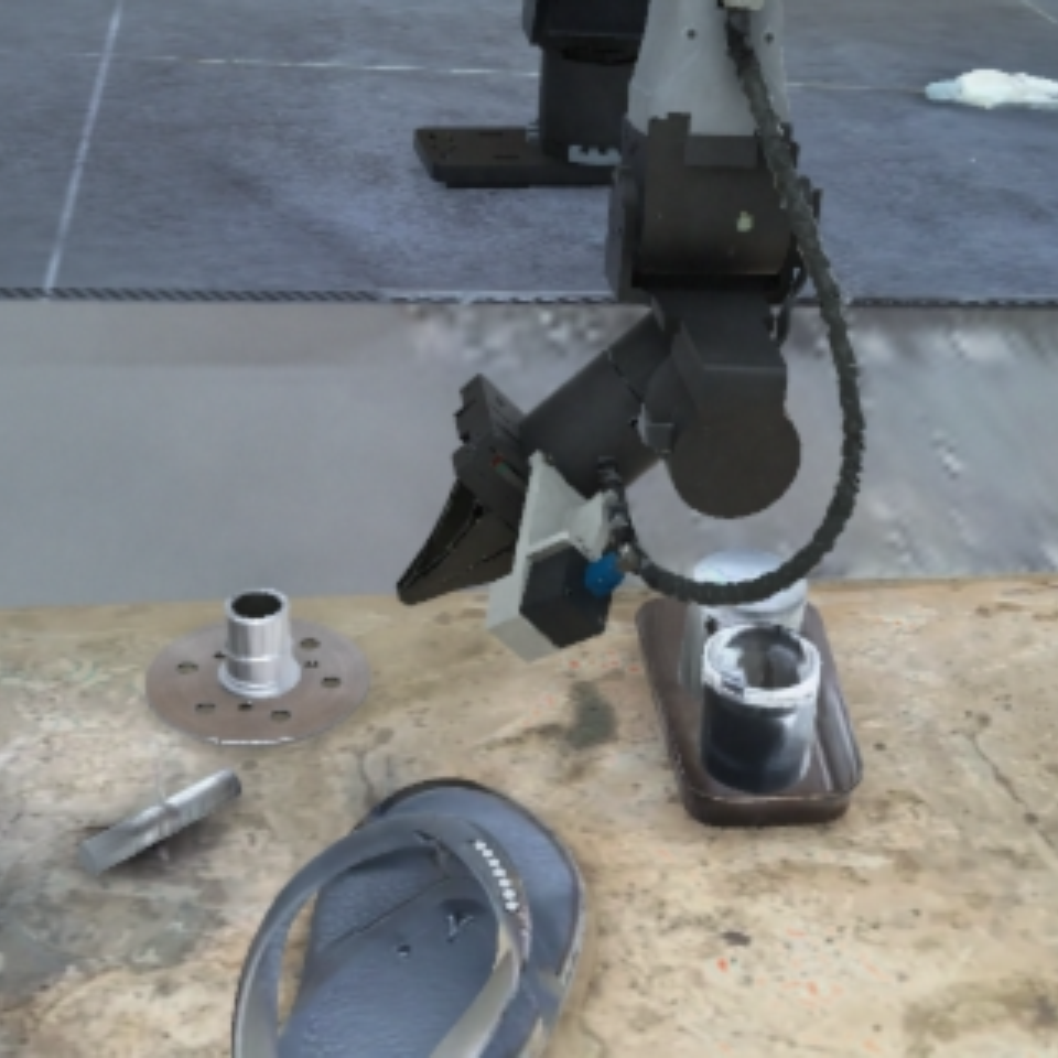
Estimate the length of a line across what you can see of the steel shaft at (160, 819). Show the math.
Physical span ≈ 7.5 cm
Edges: (81, 862), (238, 778)
Apparent span = √((238 - 81)² + (862 - 778)²) = 178 px
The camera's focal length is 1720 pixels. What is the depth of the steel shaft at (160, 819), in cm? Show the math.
Distance = focal length · physical span / apparent span = 1720 · 7.5 / 178 = 72.5 cm
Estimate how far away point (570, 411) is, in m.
0.785
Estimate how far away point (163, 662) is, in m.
0.840
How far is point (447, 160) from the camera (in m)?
0.983
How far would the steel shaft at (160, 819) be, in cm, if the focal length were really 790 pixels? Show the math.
Distance = focal length · physical span / apparent span = 790 · 7.5 / 178 = 33.3 cm
